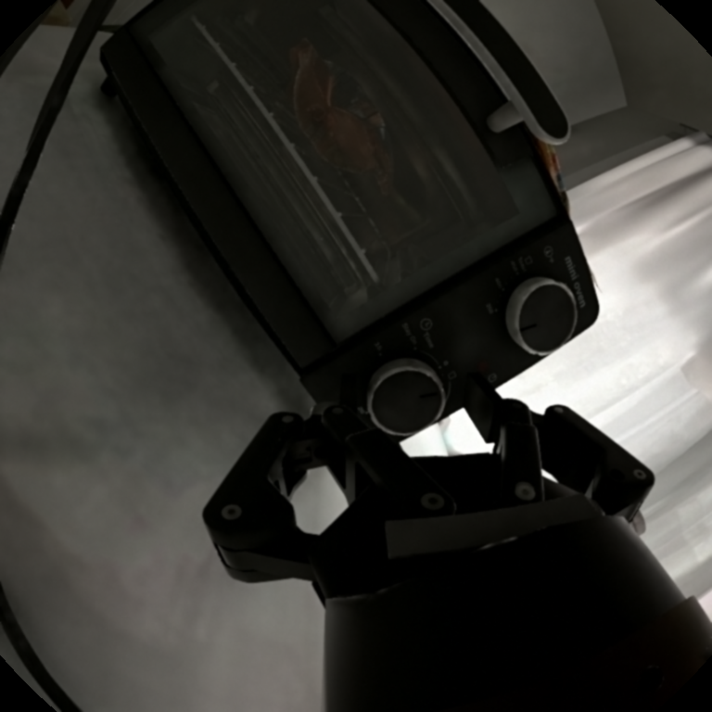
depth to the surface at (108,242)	4.5 in
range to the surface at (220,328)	6.6 in
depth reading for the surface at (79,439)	2.9 in
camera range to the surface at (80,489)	2.6 in
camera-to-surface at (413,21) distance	4.2 in
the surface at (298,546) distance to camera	2.7 in
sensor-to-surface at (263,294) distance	6.3 in
